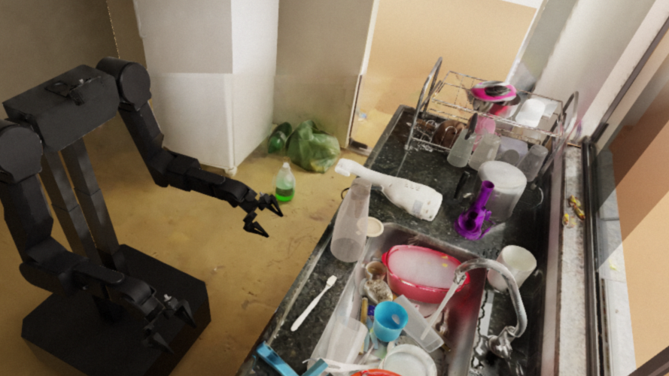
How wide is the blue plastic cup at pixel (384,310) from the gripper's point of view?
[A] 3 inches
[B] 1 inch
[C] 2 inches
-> A
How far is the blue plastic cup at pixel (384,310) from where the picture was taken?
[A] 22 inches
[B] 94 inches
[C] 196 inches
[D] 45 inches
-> D
